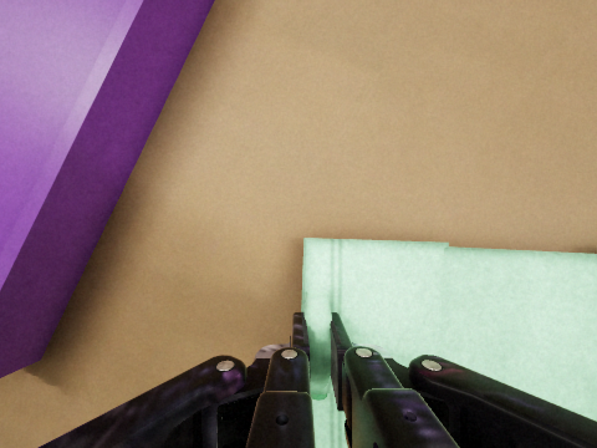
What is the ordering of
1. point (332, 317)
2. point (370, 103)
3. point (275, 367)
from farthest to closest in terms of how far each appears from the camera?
point (370, 103)
point (332, 317)
point (275, 367)

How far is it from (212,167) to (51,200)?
0.077m

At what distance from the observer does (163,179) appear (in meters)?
0.150

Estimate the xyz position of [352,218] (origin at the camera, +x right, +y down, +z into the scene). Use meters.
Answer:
(0.032, -0.003, 0.141)

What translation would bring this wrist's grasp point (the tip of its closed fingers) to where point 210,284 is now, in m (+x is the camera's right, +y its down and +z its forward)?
(-0.061, -0.018, 0.025)

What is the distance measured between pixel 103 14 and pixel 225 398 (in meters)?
0.228

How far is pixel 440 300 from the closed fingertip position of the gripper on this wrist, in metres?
0.071

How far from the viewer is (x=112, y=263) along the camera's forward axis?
5.87 inches

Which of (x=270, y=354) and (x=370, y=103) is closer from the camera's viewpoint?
(x=270, y=354)

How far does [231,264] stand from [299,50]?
13.8 cm

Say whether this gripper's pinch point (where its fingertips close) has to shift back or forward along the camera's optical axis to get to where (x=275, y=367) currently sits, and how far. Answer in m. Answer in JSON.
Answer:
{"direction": "back", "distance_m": 0.051}

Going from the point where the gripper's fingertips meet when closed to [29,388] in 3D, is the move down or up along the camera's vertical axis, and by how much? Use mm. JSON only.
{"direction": "down", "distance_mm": 47}

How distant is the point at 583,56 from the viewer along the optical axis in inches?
5.45

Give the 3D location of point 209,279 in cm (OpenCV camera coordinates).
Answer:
(-5.3, 3.3, 14.5)

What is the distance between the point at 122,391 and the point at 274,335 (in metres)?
0.098

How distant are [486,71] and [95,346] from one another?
0.287 m

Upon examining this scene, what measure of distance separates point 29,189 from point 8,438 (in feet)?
0.502

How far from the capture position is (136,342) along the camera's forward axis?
145mm

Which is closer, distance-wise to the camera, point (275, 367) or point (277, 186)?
point (275, 367)

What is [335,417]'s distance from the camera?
12.4 centimetres

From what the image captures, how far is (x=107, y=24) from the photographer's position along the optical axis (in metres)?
0.154

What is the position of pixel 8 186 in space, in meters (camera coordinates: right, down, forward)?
(-0.183, -0.024, 0.151)

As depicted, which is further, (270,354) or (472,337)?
(472,337)

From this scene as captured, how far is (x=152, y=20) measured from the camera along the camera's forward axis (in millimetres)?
122

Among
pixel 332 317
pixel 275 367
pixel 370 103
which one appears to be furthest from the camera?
pixel 370 103

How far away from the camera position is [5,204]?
5.94 inches

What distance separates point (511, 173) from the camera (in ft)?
0.451
